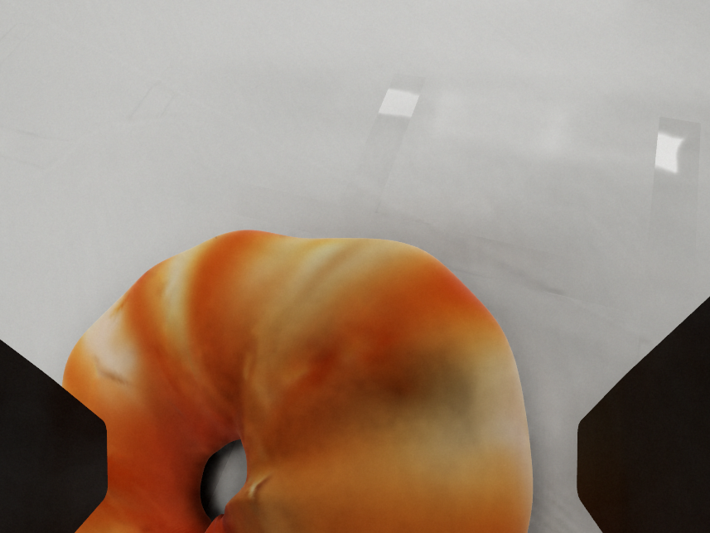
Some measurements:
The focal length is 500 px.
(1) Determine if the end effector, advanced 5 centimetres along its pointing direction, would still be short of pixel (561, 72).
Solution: Yes
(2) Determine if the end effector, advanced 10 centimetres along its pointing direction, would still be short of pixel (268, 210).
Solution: No
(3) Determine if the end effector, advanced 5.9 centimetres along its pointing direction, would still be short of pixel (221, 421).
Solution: No
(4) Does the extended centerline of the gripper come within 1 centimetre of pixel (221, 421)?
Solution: No
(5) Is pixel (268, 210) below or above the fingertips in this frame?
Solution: Above
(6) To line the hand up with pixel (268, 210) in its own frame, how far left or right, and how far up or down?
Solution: 2.8 centimetres left; 3.6 centimetres up
